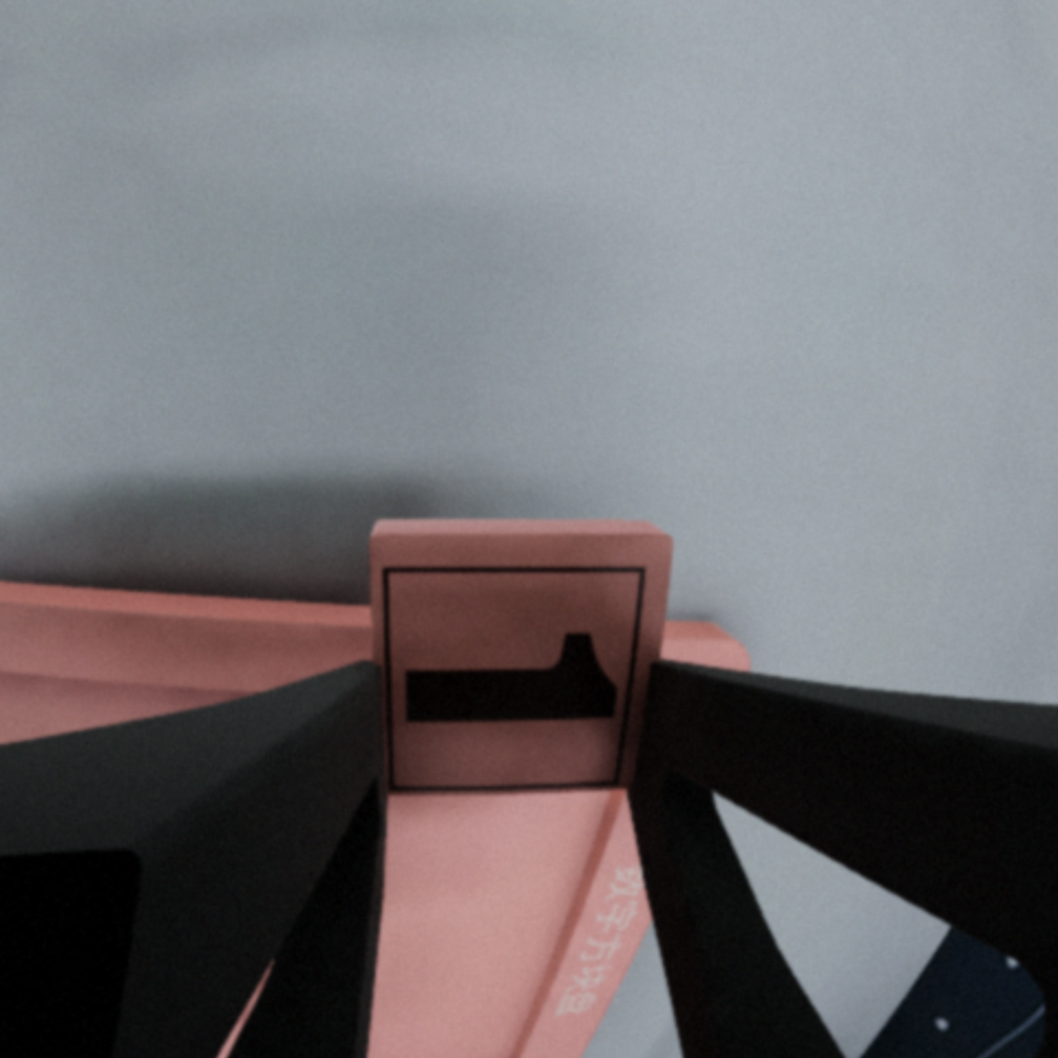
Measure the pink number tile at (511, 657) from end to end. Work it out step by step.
Real span ≈ 3.0 cm
Edges: (373, 657), (659, 657)
Span in pixels = 659 - 373 = 286 px
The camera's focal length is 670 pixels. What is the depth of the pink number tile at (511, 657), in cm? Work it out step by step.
Depth = focal length × real span / span in pixels = 670 × 3.0 / 286 = 7.0 cm
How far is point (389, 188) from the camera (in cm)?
10.4
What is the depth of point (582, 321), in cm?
11.8
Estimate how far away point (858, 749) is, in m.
0.032
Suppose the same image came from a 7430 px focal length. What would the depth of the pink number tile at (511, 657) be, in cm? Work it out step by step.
Depth = focal length × real span / span in pixels = 7430 × 3.0 / 286 = 77.9 cm
